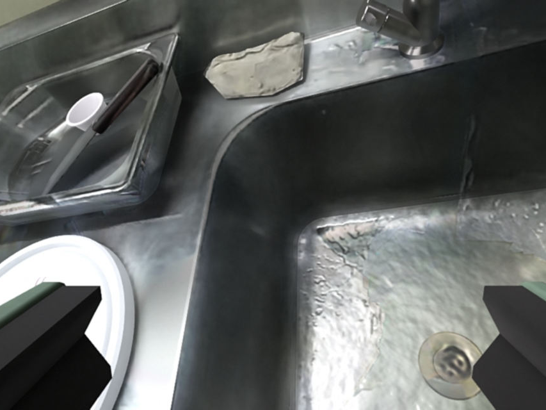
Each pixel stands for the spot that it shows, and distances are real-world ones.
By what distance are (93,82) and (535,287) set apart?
61.0cm

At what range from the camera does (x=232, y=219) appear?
428 millimetres

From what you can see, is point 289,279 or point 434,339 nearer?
point 434,339

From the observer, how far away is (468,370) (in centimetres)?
43.7

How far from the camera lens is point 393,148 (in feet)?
1.546

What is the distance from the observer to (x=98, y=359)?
7.0cm

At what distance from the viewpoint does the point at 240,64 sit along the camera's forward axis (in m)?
0.462

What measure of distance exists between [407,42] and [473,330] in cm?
38.7

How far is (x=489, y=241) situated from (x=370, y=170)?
0.685ft

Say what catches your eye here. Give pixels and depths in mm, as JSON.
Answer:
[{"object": "knife", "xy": [123, 99], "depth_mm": 434}, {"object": "sink tap handle", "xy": [367, 18], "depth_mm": 341}]

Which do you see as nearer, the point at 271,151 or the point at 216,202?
the point at 216,202

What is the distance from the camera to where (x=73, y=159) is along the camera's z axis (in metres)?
0.472

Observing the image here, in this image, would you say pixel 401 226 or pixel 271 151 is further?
pixel 401 226

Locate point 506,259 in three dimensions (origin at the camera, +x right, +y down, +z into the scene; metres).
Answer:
(0.344, 0.080, 0.482)

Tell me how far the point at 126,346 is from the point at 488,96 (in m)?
0.471

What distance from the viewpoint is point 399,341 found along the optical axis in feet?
1.586

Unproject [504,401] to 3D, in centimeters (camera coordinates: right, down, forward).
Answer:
(4.2, 3.6, 6.0)

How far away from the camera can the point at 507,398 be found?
2.33 inches
